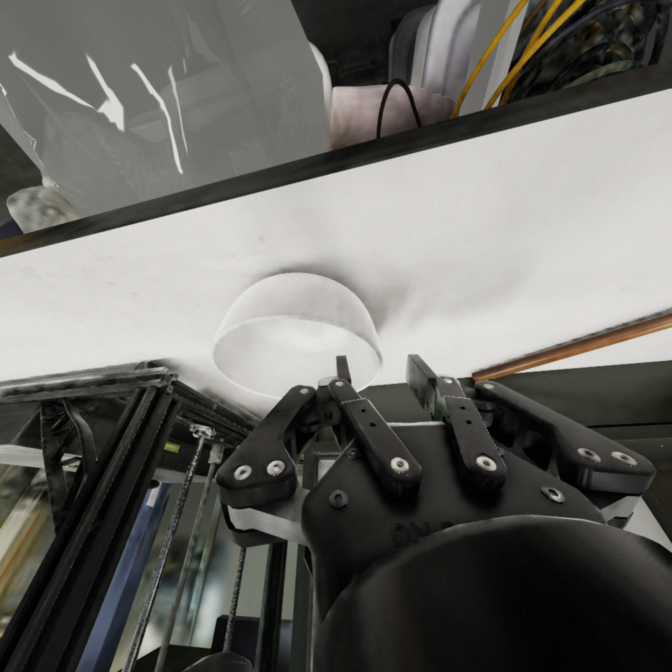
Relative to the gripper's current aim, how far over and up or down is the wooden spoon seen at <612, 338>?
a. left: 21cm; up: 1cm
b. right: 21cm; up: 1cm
b. right: 21cm; up: 1cm
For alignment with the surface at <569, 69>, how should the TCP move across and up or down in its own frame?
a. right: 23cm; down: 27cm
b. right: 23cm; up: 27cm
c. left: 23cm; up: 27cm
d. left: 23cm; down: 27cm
b. right: 23cm; up: 27cm
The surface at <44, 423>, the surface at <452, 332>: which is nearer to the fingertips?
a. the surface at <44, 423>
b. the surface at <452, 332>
b. the surface at <452, 332>
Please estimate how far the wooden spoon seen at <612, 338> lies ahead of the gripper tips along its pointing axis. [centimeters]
3cm
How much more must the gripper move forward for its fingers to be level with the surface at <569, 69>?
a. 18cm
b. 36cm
a. 18cm
